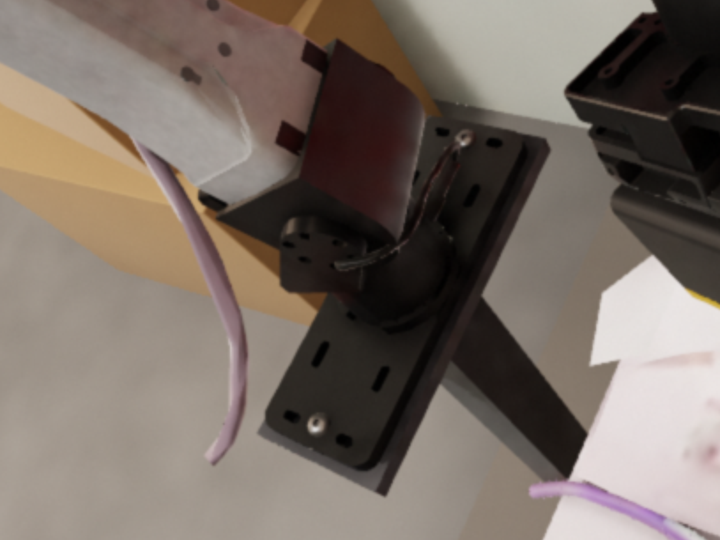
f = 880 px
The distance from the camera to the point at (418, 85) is 142 cm.
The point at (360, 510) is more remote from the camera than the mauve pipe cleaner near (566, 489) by 87 cm.
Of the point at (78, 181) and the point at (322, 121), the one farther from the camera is the point at (78, 181).
